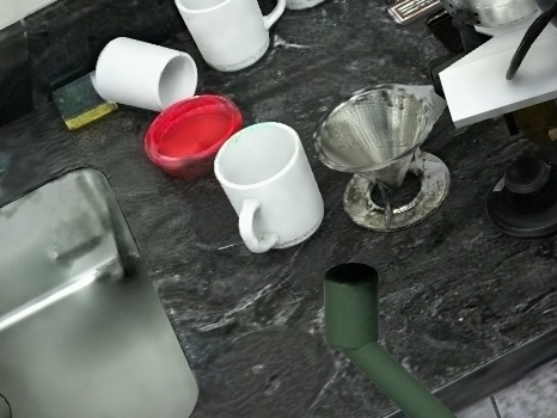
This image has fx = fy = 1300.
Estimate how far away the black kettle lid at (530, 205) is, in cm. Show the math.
Real size ≈ 6.9 cm
Opposite edges: (519, 239), (546, 162)
Size in pixels = √((546 − 519)² + (239 − 162)²) = 82 px
Depth = focal length × real size / size in pixels = 1300 × 6.9 / 82 = 109.4 cm
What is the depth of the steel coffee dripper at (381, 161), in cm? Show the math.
Real size ≈ 13.2 cm
Opposite edges: (379, 84), (384, 232)
Size in pixels = √((384 − 379)² + (232 − 84)²) = 148 px
Depth = focal length × real size / size in pixels = 1300 × 13.2 / 148 = 115.9 cm
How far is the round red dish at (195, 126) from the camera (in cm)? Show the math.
Real size ≈ 9.6 cm
Opposite edges: (166, 171), (216, 95)
Size in pixels = √((216 − 166)² + (171 − 95)²) = 91 px
Depth = focal length × real size / size in pixels = 1300 × 9.6 / 91 = 137.1 cm
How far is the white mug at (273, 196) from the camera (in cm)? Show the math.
Real size ≈ 11.5 cm
Opposite edges: (246, 128), (293, 245)
Size in pixels = √((293 − 246)² + (245 − 128)²) = 126 px
Depth = focal length × real size / size in pixels = 1300 × 11.5 / 126 = 118.7 cm
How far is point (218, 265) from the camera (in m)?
1.19
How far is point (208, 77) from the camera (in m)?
1.40
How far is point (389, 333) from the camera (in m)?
1.07
